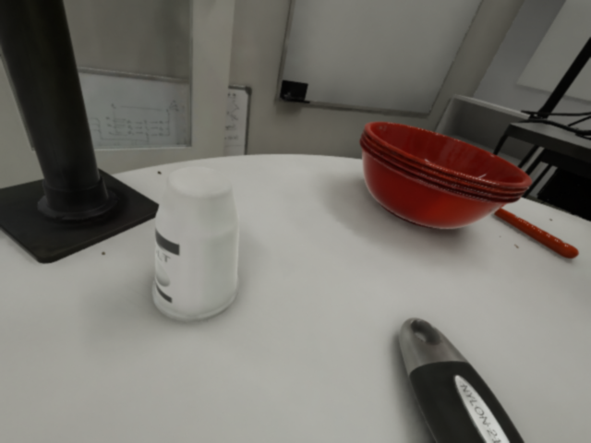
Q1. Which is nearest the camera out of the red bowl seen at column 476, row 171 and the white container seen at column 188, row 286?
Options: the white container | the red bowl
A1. the white container

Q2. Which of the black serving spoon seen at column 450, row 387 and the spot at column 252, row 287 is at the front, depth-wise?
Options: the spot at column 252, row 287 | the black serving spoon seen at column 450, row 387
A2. the black serving spoon seen at column 450, row 387

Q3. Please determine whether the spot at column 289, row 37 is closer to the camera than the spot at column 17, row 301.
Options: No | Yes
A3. No

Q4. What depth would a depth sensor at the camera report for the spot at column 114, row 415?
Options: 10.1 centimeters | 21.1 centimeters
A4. 10.1 centimeters

